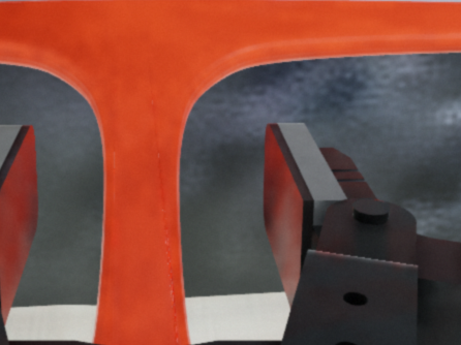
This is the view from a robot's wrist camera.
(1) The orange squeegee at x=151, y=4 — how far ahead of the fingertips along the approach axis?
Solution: 5.6 cm or so.
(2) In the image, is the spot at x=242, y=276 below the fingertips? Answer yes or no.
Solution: Yes.
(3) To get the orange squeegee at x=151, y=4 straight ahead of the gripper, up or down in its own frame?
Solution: The gripper should go up.
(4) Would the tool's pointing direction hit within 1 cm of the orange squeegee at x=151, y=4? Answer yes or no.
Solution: no
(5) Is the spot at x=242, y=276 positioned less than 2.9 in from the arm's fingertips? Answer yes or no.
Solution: no
